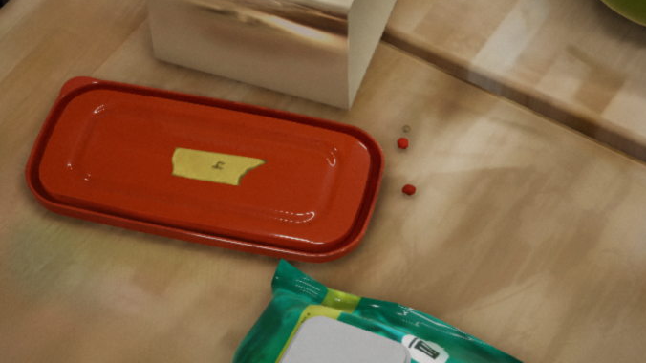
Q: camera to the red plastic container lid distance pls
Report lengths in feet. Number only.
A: 4.0
